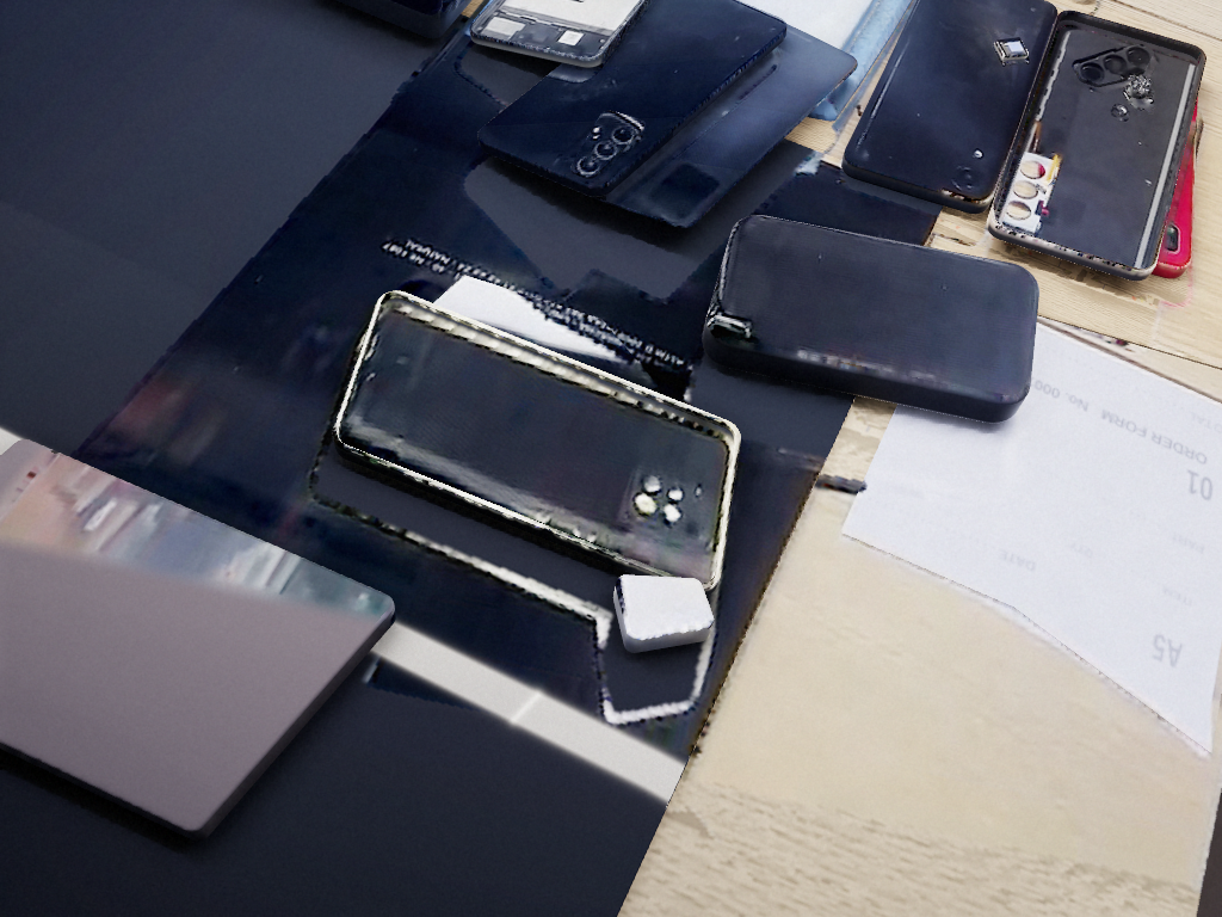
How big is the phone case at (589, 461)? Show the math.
Real span ≈ 17.0 cm
Edge pixels: (354, 368), (728, 516)
Apparent span = sqrt((728 - 354)^2 + (516 - 368)^2) = 402 px
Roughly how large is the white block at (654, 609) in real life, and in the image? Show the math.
Real span ≈ 3.6 cm
Edge pixels: (617, 616), (707, 600)
Apparent span = sqrt((707 - 617)^2 + (616 - 600)^2) = 91 px
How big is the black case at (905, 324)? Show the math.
Real span ≈ 14.2 cm
Edge pixels: (716, 286), (1034, 350)
Apparent span = sqrt((1034 - 716)^2 + (350 - 286)^2) = 324 px
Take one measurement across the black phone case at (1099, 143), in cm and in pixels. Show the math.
Real span ≈ 8.1 cm
Edge pixels: (1021, 119), (1180, 168)
Apparent span = sqrt((1180 - 1021)^2 + (168 - 119)^2) = 166 px
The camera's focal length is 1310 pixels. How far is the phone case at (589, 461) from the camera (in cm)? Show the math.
Depth = focal length * real span / apparent span = 1310 * 17.0 / 402 = 55.4 cm
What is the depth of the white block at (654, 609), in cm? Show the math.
Depth = focal length * real span / apparent span = 1310 * 3.6 / 91 = 51.8 cm
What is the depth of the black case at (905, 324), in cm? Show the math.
Depth = focal length * real span / apparent span = 1310 * 14.2 / 324 = 57.4 cm
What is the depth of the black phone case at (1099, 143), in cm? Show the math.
Depth = focal length * real span / apparent span = 1310 * 8.1 / 166 = 63.9 cm
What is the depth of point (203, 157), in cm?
62.4
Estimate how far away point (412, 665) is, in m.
0.50
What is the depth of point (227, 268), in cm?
59.1
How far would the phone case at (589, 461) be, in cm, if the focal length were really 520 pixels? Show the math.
Depth = focal length * real span / apparent span = 520 * 17.0 / 402 = 22.0 cm
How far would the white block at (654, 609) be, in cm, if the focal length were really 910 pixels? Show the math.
Depth = focal length * real span / apparent span = 910 * 3.6 / 91 = 36.0 cm
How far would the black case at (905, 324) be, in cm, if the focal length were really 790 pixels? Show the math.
Depth = focal length * real span / apparent span = 790 * 14.2 / 324 = 34.6 cm
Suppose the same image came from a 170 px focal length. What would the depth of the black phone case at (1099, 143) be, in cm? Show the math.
Depth = focal length * real span / apparent span = 170 * 8.1 / 166 = 8.3 cm
